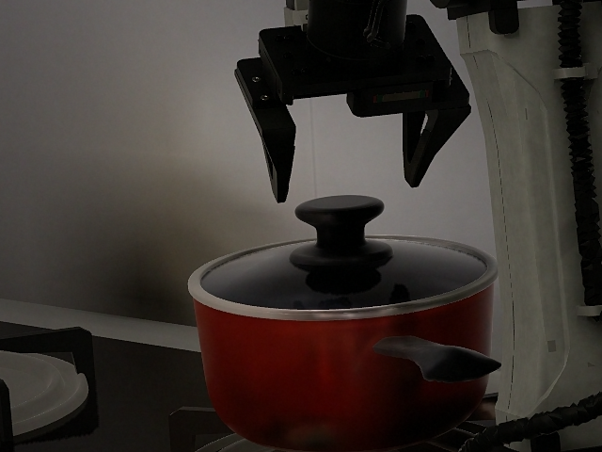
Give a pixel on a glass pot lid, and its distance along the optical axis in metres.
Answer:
(404, 264), 1.360 metres

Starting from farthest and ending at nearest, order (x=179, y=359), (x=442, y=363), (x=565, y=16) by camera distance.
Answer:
(x=179, y=359) > (x=442, y=363) > (x=565, y=16)

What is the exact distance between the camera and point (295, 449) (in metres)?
1.338

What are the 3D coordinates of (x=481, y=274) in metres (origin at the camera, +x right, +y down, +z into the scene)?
(0.110, 0.030, 1.366)

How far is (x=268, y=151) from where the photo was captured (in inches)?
51.17

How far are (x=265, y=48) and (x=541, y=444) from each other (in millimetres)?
410

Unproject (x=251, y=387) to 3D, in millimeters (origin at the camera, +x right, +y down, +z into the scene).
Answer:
(-29, 96, 1332)

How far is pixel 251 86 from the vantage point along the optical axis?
1.309 metres

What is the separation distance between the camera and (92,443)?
5.036ft

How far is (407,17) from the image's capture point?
1.341 meters

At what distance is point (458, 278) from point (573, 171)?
0.385 m

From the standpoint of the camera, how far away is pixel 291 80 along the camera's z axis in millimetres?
1278

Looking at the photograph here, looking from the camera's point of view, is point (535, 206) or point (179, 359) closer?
point (535, 206)

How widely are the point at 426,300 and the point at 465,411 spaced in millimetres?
87

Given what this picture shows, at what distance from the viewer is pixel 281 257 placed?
1388 millimetres

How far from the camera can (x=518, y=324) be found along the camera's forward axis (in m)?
0.992

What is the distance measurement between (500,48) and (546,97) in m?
0.029

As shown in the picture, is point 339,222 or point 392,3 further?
point 339,222
